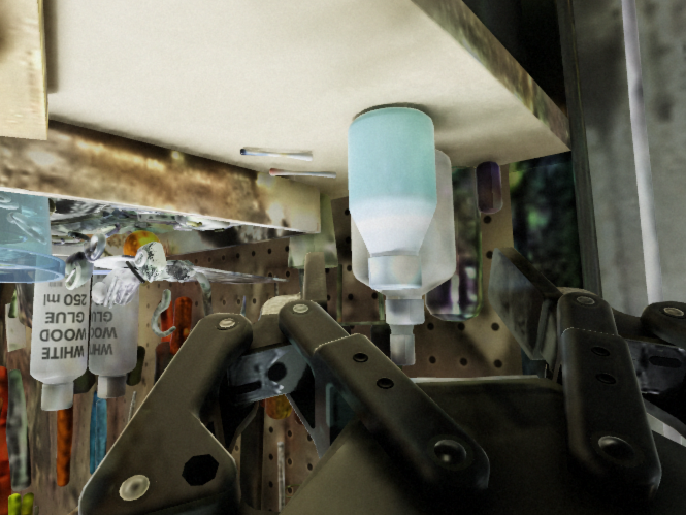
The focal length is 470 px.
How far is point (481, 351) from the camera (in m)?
0.335
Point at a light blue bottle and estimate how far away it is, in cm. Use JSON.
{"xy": [388, 215], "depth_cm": 20.3}
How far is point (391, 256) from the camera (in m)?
0.206
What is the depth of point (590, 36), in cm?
32.5
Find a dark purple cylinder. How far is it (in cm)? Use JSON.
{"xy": [487, 190], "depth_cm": 28.4}
